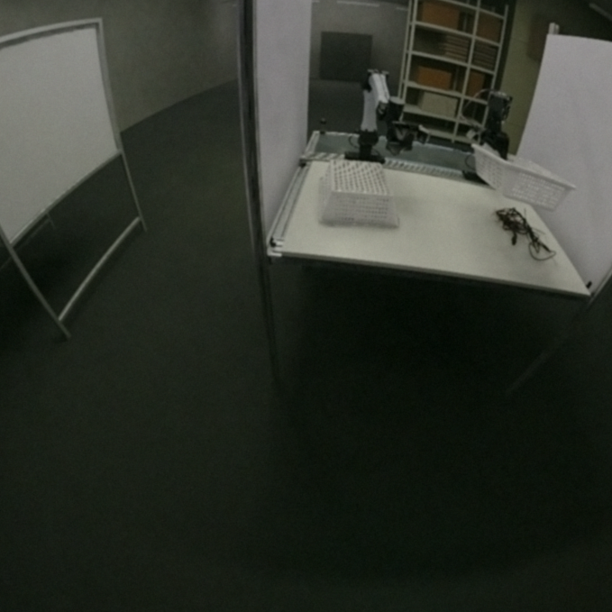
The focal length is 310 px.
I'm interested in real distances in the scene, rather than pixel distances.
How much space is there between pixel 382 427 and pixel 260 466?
0.551m

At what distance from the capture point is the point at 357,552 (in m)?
0.908

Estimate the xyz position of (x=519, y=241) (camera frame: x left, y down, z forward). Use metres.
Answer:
(-0.811, -0.241, 0.958)

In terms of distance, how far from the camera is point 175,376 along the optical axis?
141.8 centimetres

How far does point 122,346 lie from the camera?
151.5 cm

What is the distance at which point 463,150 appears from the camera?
62.82 inches

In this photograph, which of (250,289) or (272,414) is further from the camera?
(250,289)

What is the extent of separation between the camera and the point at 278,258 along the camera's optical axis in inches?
35.34

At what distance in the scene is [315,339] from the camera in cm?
159.2

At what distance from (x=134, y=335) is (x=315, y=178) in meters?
1.286

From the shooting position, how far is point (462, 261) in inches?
33.66

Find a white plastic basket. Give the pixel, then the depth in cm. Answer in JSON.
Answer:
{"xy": [484, 167], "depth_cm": 82.8}

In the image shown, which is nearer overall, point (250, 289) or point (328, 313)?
point (328, 313)

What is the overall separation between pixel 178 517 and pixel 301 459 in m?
0.583

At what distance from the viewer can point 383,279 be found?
1.901 meters

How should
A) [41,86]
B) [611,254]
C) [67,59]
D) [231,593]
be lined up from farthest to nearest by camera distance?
[67,59], [41,86], [231,593], [611,254]

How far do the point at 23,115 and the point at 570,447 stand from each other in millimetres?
3293

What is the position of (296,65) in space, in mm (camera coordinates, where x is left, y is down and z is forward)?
(48, -965, 976)
